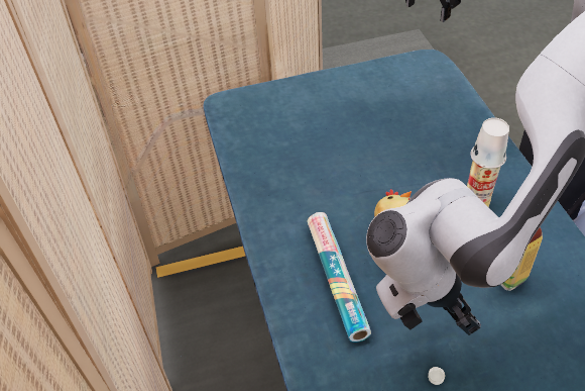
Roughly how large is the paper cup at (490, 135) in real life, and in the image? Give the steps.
Physical size ≈ 10.1 cm
Opposite edges: (487, 167), (492, 118)
Apparent size = √((492 − 487)² + (167 − 118)²) = 49 px
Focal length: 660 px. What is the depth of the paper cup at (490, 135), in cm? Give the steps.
Depth = focal length × physical size / apparent size = 660 × 10.1 / 49 = 136.0 cm
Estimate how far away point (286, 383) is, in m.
1.21
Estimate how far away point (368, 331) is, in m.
1.25
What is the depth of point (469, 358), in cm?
123.7
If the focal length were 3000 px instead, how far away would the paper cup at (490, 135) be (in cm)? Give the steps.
Depth = focal length × physical size / apparent size = 3000 × 10.1 / 49 = 618.4 cm
